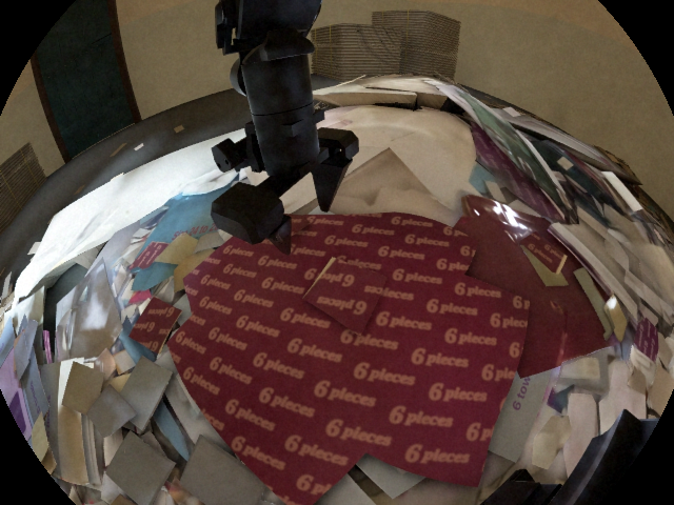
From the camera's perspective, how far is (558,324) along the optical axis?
0.232m

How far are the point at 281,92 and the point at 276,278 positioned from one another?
0.223m

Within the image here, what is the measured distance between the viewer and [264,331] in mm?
268

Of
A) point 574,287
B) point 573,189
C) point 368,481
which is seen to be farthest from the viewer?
point 573,189

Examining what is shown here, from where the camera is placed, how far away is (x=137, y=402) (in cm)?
20.1

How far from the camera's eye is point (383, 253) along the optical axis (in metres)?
0.317

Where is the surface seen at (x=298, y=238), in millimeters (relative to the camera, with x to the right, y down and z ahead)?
(-55, -20, 356)

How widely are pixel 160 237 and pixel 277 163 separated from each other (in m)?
0.436

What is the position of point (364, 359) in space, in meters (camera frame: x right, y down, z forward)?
(0.028, 0.107, 0.234)

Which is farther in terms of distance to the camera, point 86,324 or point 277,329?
point 86,324

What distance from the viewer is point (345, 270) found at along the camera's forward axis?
0.306 m

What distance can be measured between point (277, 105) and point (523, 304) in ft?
1.076

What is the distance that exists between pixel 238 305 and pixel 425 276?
235mm

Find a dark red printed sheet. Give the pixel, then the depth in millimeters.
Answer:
[397,371], 220 millimeters

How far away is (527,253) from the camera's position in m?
0.314

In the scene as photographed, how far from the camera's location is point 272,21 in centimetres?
12.4

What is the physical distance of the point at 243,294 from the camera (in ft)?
1.007

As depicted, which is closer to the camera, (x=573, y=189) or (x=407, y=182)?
(x=407, y=182)
